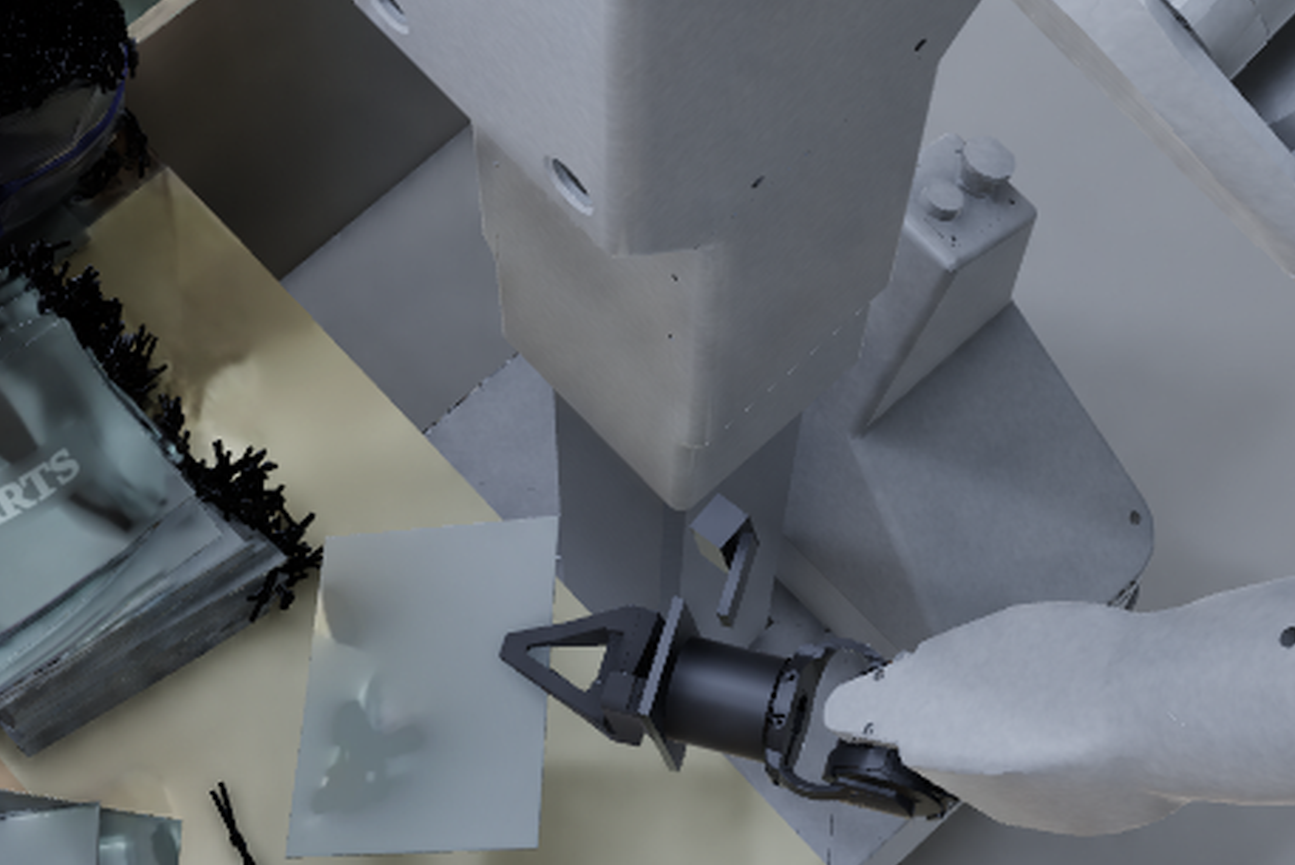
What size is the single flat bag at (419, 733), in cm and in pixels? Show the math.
True span ≈ 18.3 cm
Edge pixels: (412, 853), (432, 528)
Span in the image = √((432 − 412)² + (853 − 528)²) = 326 px
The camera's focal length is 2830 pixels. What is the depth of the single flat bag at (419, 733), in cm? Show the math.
Distance from the camera = focal length × true span / span in the image = 2830 × 18.3 / 326 = 158.9 cm
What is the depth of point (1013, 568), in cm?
212.1
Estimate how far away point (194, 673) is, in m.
1.722
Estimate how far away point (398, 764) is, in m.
1.516
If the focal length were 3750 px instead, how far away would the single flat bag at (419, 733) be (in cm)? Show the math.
Distance from the camera = focal length × true span / span in the image = 3750 × 18.3 / 326 = 210.5 cm
